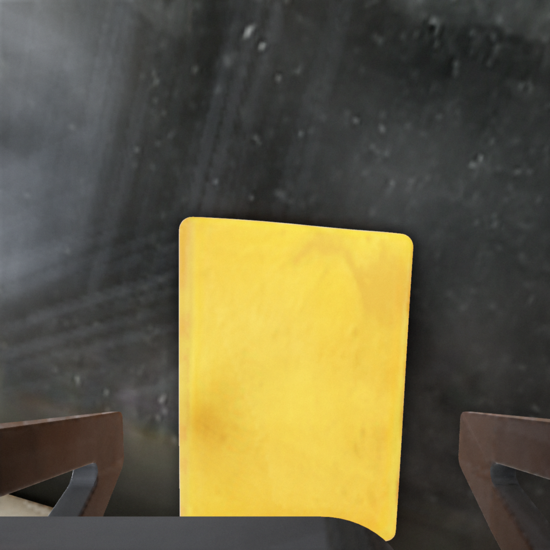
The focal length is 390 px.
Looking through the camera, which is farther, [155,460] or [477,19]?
[155,460]

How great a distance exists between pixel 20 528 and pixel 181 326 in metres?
0.094

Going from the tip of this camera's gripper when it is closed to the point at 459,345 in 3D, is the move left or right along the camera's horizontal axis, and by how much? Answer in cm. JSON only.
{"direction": "right", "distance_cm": 6.3}

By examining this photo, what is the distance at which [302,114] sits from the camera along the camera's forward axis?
130 mm

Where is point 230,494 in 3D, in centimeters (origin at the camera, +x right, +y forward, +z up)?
(-1.4, 12.5, -7.1)

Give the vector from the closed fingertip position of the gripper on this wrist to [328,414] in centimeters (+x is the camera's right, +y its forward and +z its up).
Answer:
(1.2, 1.9, -0.1)

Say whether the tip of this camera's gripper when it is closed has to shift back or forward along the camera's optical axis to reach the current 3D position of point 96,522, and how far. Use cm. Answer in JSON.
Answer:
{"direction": "back", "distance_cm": 7.8}

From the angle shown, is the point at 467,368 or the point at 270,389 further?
the point at 467,368

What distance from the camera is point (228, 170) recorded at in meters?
0.132

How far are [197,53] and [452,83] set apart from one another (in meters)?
0.084

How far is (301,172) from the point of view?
0.133 m

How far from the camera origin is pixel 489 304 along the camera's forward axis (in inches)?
5.50

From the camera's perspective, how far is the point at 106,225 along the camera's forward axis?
0.135 m

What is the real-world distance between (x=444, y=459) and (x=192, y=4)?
183mm

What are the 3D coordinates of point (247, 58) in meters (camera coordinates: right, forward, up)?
(-0.009, 0.127, 0.071)

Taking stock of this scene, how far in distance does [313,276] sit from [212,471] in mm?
70

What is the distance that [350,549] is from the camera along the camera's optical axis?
2.2 cm

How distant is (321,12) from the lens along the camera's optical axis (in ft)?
0.411

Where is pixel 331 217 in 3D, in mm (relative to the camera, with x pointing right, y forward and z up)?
(20, 135, 20)

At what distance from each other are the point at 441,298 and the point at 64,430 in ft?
0.397

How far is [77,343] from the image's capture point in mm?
141

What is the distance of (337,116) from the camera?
0.130 metres

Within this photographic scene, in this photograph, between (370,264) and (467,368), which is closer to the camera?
(370,264)

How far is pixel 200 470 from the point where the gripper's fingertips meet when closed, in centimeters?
4.1

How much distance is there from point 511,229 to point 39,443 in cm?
14.8
